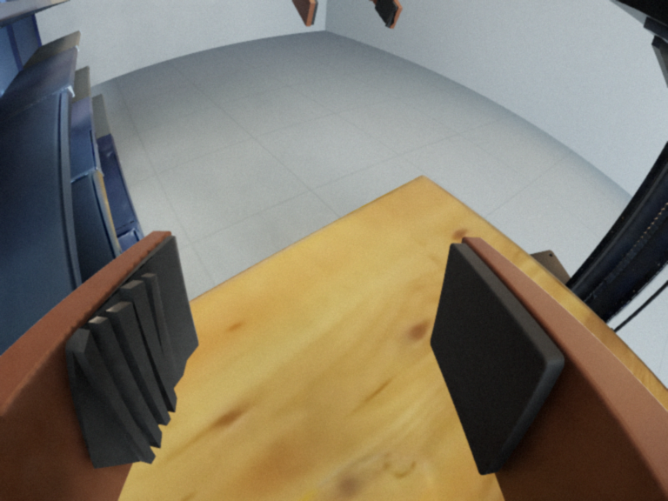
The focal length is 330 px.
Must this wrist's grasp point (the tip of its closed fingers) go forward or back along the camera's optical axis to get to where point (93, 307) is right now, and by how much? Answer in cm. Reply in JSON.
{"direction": "back", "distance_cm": 3.1}

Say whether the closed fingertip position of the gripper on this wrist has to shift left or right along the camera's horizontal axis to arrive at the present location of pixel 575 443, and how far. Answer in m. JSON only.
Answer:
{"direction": "right", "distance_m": 0.030}

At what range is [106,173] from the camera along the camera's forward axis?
131.5 cm

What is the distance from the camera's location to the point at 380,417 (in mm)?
176

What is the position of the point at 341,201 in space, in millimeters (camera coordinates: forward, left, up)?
(1498, -33, 222)

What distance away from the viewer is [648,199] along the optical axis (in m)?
0.43

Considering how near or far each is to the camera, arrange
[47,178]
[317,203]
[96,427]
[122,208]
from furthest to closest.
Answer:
[317,203] → [122,208] → [47,178] → [96,427]

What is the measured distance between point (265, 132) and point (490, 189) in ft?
4.37

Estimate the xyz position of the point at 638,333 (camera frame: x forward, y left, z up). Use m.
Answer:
(1.088, -1.455, -0.396)

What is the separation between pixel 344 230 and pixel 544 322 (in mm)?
239

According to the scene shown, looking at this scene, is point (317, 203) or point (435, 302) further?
point (317, 203)

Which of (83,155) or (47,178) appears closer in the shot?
(47,178)

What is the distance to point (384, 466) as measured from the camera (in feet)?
0.51

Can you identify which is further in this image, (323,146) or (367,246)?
(323,146)

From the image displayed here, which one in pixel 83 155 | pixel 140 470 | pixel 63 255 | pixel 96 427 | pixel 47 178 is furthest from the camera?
pixel 83 155

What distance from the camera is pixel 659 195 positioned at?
0.40 metres

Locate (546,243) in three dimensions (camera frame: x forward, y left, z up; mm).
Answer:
(1428, -1055, 37)

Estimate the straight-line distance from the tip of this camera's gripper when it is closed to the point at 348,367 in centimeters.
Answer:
14.4

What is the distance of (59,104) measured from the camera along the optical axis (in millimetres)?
582

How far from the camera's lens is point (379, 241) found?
0.27 meters

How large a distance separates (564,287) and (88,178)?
1206 millimetres

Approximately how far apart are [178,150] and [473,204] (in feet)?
5.38

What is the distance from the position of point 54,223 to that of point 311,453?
1.351 ft

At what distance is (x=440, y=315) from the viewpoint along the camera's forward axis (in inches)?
2.62

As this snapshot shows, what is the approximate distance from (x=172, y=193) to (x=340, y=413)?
1.56 meters

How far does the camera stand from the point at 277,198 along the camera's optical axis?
148.3 centimetres

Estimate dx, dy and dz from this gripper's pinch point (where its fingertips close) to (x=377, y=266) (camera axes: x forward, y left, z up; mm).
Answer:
(183, -36, -3)
